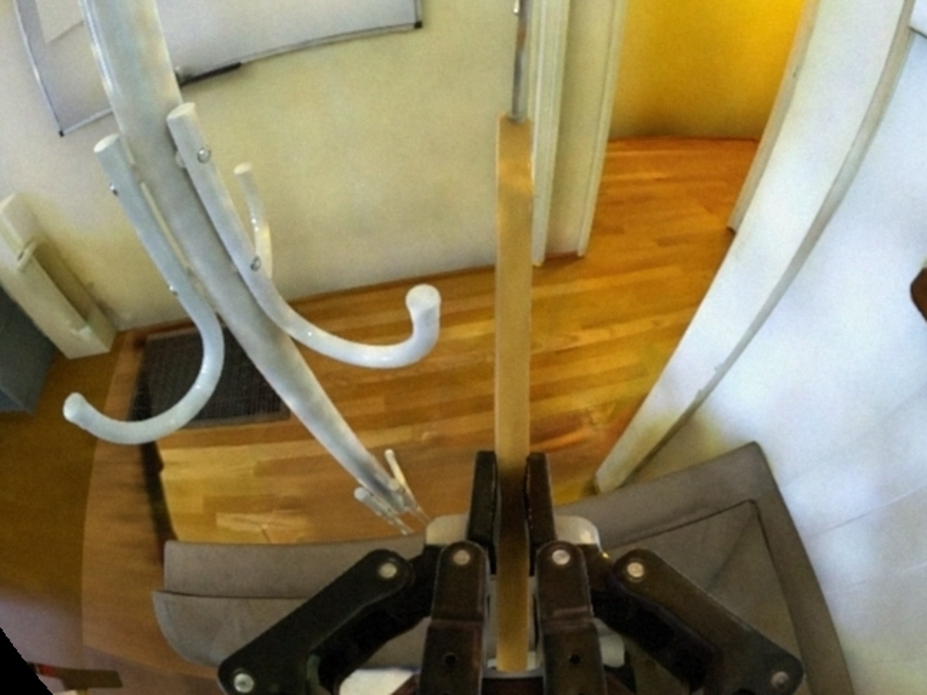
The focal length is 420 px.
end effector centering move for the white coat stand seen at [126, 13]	left by 169 mm, up by 183 mm
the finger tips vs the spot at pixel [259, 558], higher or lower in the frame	higher
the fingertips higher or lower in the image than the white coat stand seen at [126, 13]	lower
